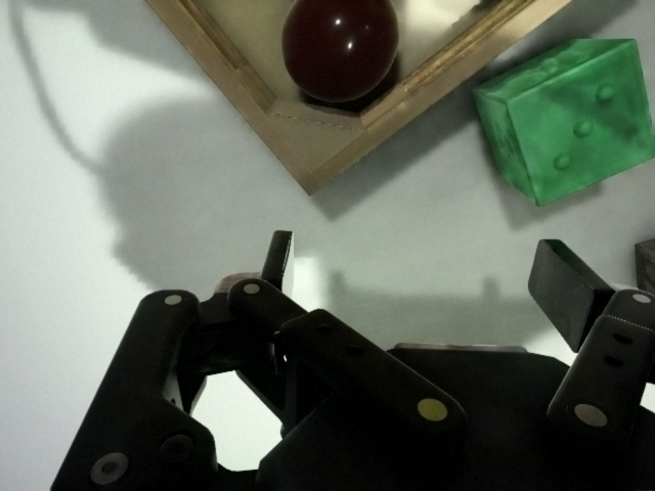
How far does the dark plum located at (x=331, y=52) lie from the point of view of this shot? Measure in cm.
Approx. 18.6 cm.
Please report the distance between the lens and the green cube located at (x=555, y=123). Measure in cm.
Approx. 19.3 cm.
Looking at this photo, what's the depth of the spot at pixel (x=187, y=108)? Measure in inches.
Approx. 9.6 in.
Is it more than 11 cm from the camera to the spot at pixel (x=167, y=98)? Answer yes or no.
Yes.
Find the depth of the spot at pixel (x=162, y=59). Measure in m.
Approx. 0.233 m.
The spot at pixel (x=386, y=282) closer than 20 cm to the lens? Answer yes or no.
No.
